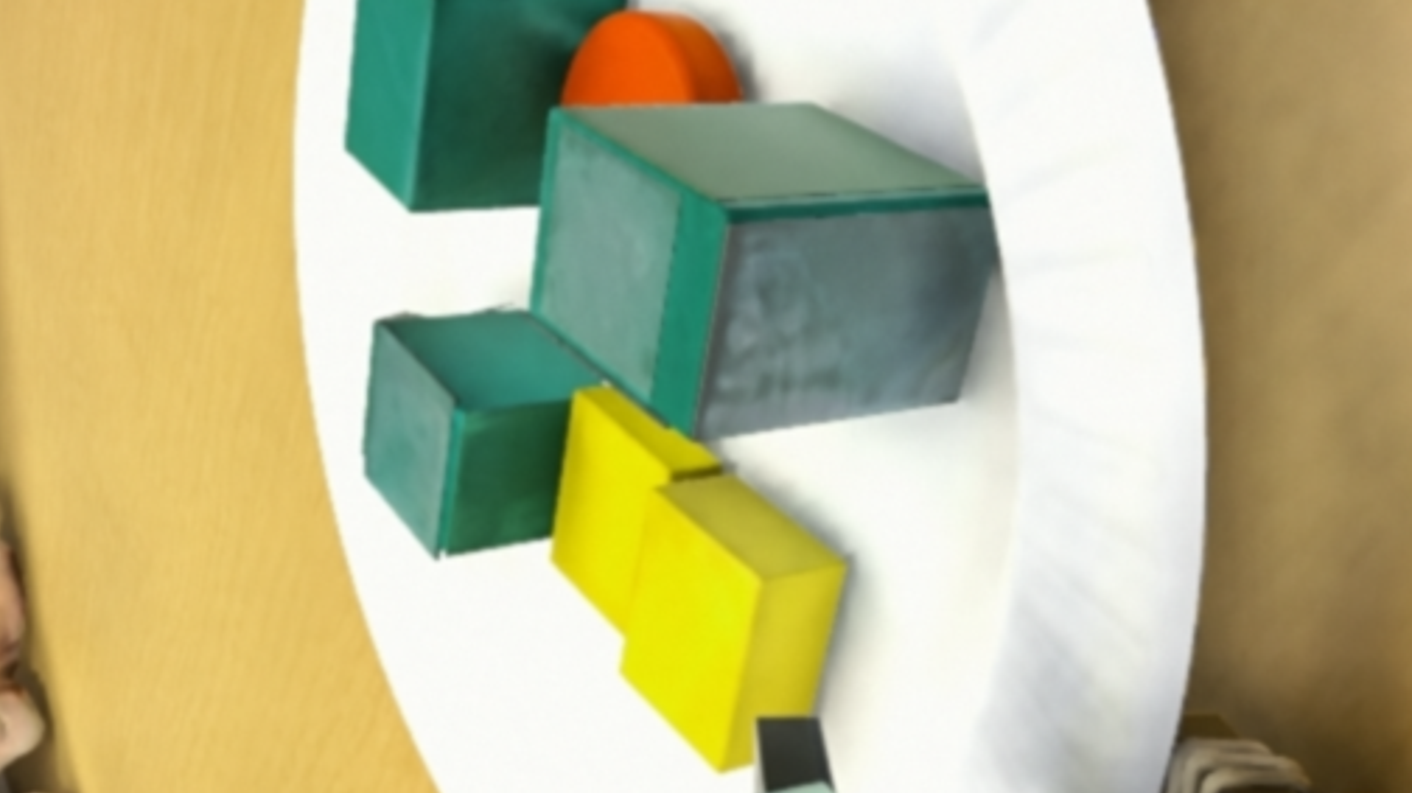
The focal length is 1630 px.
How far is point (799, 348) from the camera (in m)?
0.18
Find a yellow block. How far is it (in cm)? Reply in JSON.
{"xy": [724, 553], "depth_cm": 21.7}
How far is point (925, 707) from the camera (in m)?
0.21
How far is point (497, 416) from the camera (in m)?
0.25
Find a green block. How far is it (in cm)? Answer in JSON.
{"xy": [446, 480], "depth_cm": 25.3}
